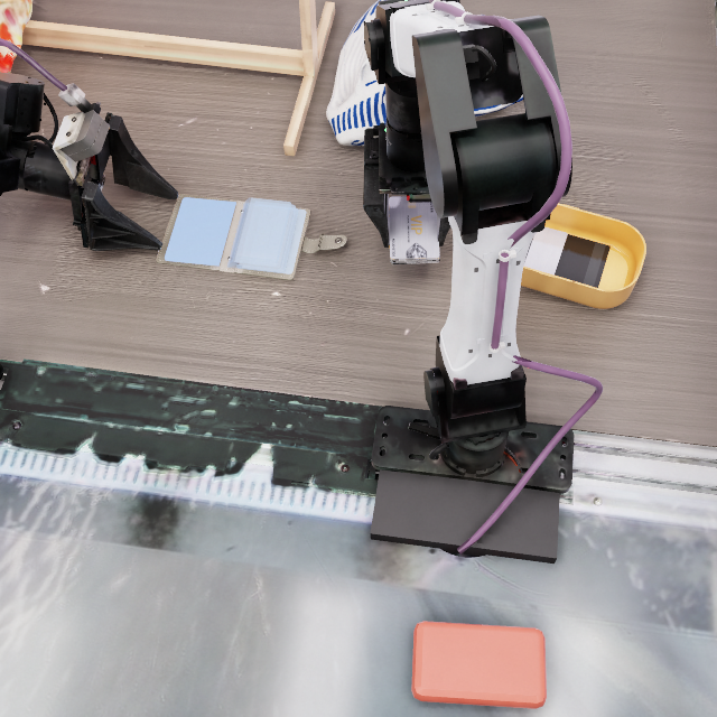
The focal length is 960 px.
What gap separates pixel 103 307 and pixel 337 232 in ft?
0.936

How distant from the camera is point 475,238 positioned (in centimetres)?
69.4

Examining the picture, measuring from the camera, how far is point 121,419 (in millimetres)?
1026

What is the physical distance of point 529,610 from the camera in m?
0.913

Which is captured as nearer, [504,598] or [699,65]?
[504,598]

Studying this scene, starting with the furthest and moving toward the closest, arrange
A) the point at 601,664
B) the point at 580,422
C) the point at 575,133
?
the point at 575,133
the point at 580,422
the point at 601,664

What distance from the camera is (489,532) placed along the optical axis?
93.4 cm

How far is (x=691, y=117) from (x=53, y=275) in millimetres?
813

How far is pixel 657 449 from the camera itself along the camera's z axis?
99.7 centimetres

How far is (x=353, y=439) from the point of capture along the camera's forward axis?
3.307 feet

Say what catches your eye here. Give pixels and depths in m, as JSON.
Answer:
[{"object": "grey card holder", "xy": [202, 225], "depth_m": 1.151}, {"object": "yellow oval tray", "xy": [612, 285], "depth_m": 1.094}, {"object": "wooden clothes rack", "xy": [206, 53], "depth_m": 1.256}]

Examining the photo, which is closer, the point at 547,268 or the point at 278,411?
the point at 278,411

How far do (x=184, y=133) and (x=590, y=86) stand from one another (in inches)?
20.85

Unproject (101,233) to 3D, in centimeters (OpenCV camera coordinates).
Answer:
(-29.2, -14.2, 109.5)

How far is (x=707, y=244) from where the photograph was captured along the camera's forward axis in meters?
1.124

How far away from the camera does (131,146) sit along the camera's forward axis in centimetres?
110.6

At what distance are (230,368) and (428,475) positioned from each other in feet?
0.832

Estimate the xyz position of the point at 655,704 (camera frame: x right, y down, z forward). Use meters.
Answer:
(0.268, 0.311, 0.868)
